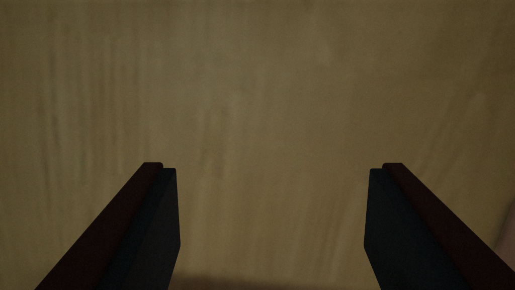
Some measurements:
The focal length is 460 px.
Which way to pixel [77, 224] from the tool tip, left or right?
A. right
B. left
B

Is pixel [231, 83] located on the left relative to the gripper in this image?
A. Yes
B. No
A

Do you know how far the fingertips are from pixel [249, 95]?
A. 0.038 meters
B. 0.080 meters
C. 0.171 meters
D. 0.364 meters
C

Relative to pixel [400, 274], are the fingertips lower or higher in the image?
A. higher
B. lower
A

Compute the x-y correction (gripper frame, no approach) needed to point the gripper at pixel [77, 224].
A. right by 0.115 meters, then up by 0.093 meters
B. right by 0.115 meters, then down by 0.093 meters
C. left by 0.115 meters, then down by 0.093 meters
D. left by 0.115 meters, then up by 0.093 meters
C

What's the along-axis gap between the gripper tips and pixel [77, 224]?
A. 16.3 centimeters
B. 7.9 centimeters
A

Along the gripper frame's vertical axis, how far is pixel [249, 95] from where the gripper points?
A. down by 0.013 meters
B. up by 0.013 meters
A

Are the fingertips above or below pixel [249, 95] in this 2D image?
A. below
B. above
A

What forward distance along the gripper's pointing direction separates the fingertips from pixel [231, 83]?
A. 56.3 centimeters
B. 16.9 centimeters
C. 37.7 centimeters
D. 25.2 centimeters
B

